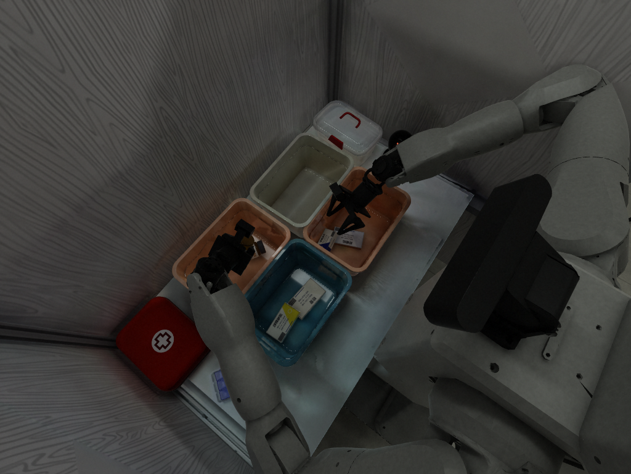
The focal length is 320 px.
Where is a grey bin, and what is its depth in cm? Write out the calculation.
Position in the image: (284, 189)
Opposite edges: (274, 161), (328, 199)
Apparent size = √((328 - 274)² + (199 - 161)²) = 66 px
Actual size ≈ 23.0 cm
Depth = focal length · actual size / apparent size = 320 · 23.0 / 66 = 111.5 cm
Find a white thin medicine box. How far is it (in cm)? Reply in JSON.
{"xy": [312, 294], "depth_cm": 105.5}
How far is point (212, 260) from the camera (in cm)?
70.4
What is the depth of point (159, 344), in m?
0.955
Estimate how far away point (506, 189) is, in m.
0.325
